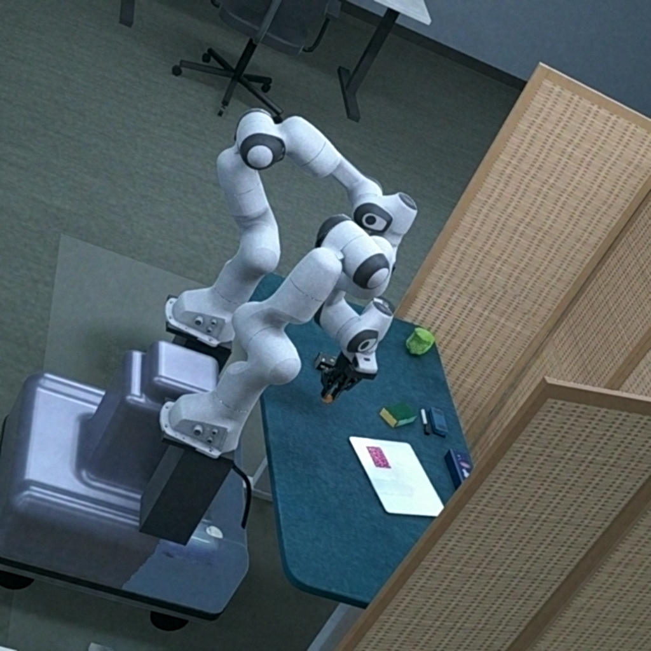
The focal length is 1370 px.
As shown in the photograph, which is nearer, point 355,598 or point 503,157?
point 355,598

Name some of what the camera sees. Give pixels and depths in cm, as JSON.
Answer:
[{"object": "whiteboard", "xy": [418, 490], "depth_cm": 393.7}]

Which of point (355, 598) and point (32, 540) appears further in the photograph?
point (32, 540)

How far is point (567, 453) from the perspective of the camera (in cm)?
278.6

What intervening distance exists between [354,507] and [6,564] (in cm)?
97.7

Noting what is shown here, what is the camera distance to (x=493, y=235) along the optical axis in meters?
4.546

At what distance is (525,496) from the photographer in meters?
2.836

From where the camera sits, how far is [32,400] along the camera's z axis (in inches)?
159.14

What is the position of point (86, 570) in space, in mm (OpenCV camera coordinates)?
(-668, 686, 3840)

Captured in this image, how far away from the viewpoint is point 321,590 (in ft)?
11.221

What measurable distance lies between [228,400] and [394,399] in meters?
0.854

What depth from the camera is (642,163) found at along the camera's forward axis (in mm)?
4382

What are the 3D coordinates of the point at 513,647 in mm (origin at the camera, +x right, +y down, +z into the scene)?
(438, 751, 3199)

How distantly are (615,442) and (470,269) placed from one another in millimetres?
1857

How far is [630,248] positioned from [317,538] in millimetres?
1543

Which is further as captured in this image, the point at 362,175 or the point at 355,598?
the point at 362,175

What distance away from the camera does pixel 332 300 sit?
147.92 inches

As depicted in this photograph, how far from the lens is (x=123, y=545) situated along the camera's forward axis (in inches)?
149.46
